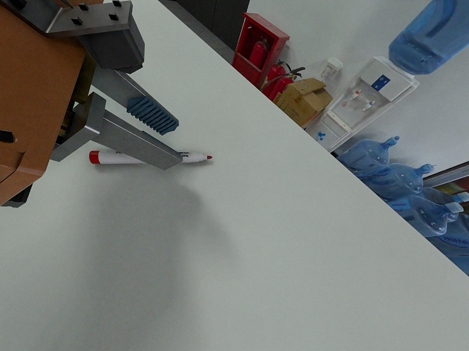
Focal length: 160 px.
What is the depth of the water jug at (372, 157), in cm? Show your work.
Real span: about 26.5 cm
Opposite edges: (363, 139), (379, 170)
Span in pixels = sqrt((379 - 363)^2 + (170 - 139)^2) = 35 px
Distance from the camera = focal length * real span / span in pixels = 160 * 26.5 / 35 = 121.1 cm
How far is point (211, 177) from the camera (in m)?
0.194
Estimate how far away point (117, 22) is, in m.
0.072
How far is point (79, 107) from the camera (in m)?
0.086
